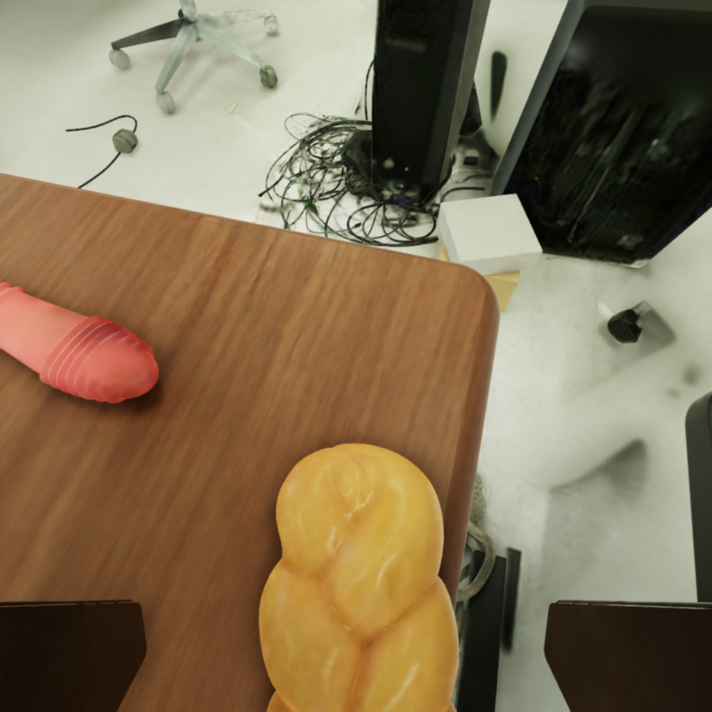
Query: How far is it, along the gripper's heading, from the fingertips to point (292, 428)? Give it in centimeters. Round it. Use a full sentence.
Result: To be level with point (292, 428), the gripper must still advance 5 centimeters.
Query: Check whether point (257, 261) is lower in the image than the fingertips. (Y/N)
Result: N.
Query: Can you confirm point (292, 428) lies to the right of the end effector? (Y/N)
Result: N.
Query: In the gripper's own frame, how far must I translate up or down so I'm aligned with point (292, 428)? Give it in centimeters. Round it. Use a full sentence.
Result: For the arm to point straight at point (292, 428), its up/down shift in the gripper's frame is 2 centimeters up.
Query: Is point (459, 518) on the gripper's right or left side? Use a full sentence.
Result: To reach point (459, 518), the hand has to go right.
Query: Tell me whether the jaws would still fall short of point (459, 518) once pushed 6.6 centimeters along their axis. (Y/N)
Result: N.
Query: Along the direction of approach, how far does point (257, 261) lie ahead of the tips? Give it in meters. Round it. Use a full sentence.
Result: The approach-axis offset between the TCP and point (257, 261) is 0.09 meters.
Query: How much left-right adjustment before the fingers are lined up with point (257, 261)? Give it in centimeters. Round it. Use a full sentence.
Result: The left/right gap between the gripper fingers and point (257, 261) measures 3 centimeters to the left.
